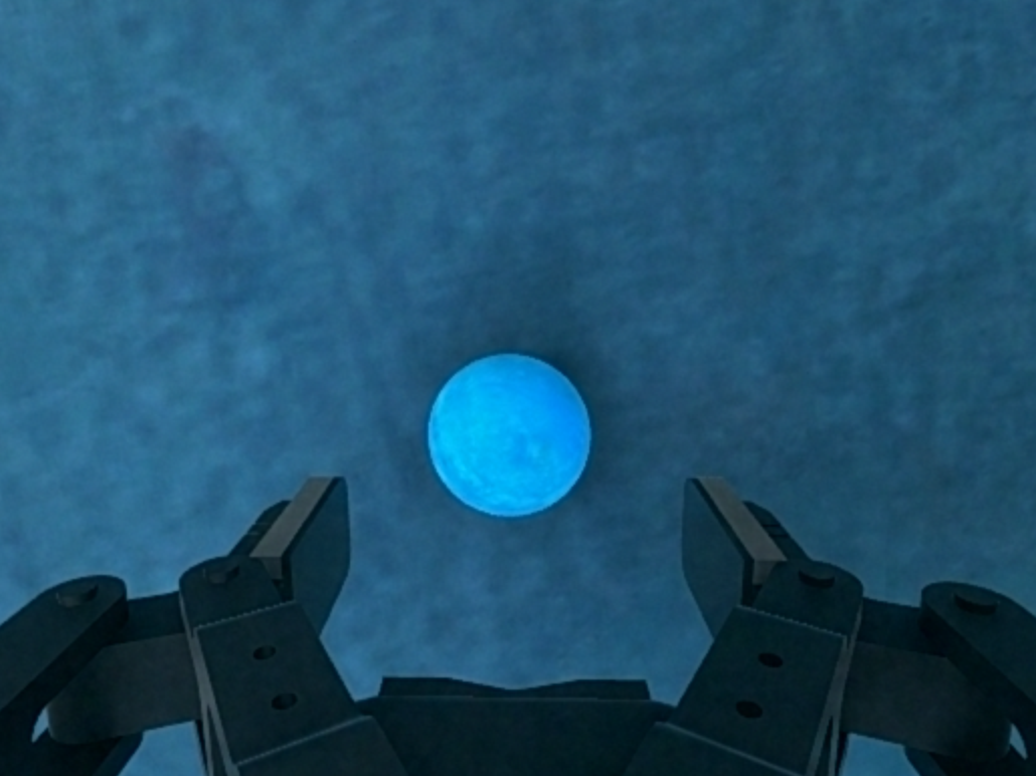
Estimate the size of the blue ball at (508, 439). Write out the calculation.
Physical size: about 4.8 cm
Edges: (508, 353), (508, 516)
Size in pixels = 516 - 353 = 163 px
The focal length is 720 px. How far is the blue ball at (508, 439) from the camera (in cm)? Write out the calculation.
Distance = focal length * physical size / size in pixels = 720 * 4.8 / 163 = 21.2 cm
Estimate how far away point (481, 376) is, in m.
0.209
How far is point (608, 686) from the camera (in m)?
0.083
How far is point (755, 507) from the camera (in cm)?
13.7
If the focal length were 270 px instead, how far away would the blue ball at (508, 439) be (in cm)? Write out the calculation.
Distance = focal length * physical size / size in pixels = 270 * 4.8 / 163 = 8.0 cm
